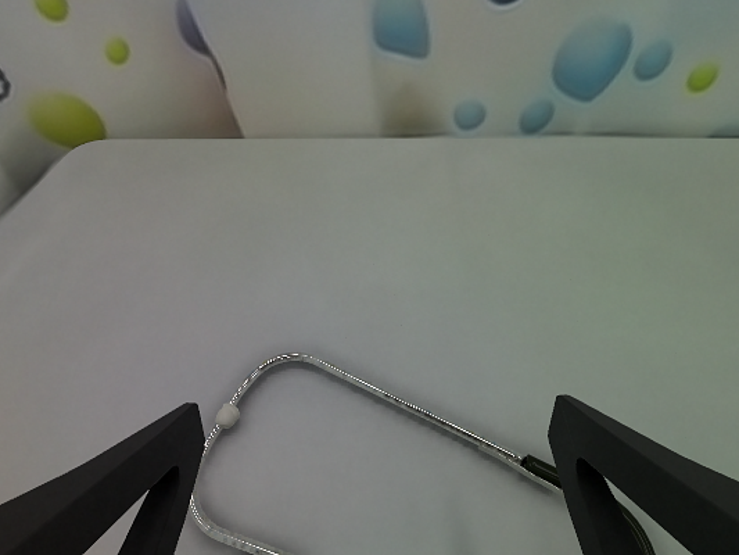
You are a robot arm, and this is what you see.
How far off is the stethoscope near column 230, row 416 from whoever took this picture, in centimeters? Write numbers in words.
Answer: twenty centimetres
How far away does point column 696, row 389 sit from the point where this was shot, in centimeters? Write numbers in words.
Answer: twenty-two centimetres
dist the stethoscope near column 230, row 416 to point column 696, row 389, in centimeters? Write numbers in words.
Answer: twenty-three centimetres
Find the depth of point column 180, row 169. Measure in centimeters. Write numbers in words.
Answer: thirty-five centimetres
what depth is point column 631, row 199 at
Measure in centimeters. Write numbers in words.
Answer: thirty-two centimetres
